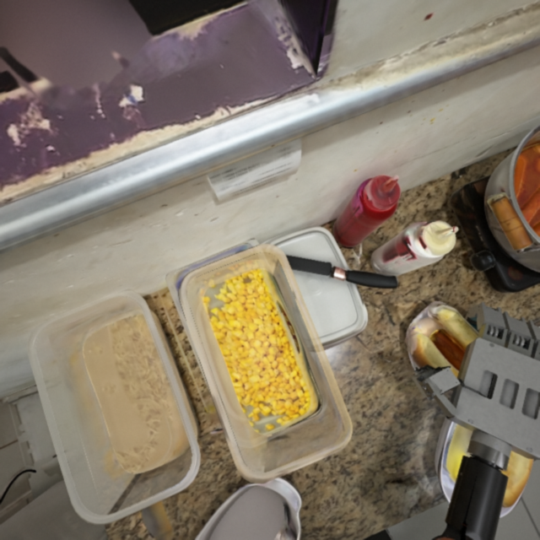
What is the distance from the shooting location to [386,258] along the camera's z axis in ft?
1.756

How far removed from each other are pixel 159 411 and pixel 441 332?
50.8 centimetres

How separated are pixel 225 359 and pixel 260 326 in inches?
2.77

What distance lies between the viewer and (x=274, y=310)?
491 mm

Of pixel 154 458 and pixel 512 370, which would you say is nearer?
pixel 512 370

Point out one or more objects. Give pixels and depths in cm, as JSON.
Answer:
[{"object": "sausage pot", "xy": [515, 233], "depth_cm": 42.9}, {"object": "white squeeze bottle", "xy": [400, 251], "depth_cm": 47.5}]

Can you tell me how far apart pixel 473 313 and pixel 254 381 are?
14.64 inches

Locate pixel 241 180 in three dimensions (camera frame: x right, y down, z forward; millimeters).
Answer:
(-25, -80, 282)

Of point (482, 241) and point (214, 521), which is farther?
point (482, 241)

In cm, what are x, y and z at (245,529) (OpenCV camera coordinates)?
(-4.3, 45.1, 55.3)

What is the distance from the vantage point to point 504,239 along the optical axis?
0.520 m

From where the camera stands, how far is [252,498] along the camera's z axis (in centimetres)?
56.1

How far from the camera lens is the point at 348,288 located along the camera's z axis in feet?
1.854

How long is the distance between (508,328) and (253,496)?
49.6 centimetres

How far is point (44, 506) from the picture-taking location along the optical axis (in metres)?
1.111

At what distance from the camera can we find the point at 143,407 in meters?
0.551

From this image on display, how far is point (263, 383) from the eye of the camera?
18.27 inches

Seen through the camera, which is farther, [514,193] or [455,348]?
[455,348]
